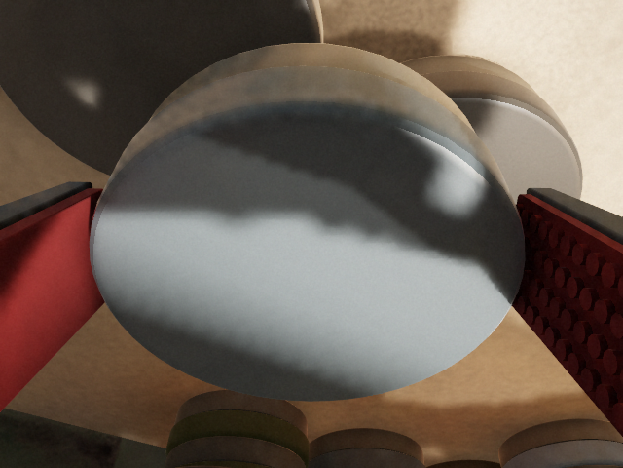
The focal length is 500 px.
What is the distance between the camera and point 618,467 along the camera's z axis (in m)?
0.26

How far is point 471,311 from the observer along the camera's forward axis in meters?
0.09

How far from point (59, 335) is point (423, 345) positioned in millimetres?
67

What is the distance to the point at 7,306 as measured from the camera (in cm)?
6.6

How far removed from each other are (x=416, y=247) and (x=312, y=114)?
0.098ft

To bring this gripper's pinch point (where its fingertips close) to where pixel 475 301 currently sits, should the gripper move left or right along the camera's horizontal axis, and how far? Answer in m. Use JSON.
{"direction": "right", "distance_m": 0.031}

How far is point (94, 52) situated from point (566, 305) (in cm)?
10.8

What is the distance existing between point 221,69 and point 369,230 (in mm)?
36

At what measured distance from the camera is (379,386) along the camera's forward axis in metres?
0.11

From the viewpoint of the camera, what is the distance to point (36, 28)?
10.9cm

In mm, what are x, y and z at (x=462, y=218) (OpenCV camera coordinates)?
(24, -2, 79)

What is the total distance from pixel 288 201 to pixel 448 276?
32 mm

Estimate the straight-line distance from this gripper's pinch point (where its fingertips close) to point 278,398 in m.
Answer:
0.04

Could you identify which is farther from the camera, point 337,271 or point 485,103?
point 485,103

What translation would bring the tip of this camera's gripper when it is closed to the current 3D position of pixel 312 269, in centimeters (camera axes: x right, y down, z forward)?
(0.1, 0.7, -2.1)

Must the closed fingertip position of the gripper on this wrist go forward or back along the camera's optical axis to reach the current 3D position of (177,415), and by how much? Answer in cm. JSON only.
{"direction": "forward", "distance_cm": 16.9}

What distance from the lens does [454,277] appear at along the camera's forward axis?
88 mm

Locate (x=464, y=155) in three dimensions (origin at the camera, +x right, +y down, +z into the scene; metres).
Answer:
(0.022, -0.011, 0.072)

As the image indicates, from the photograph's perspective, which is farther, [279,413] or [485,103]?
[279,413]

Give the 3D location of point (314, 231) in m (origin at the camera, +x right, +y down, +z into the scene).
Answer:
(0.001, 0.000, 0.081)

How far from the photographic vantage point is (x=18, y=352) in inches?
2.68

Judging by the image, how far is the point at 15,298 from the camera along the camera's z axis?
6.7 cm

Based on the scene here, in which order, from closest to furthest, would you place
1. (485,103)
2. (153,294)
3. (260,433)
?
(153,294) < (485,103) < (260,433)

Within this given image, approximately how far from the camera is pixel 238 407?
0.850ft

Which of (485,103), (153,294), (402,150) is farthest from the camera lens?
(485,103)

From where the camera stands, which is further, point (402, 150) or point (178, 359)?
point (178, 359)

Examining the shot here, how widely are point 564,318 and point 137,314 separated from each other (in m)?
0.07
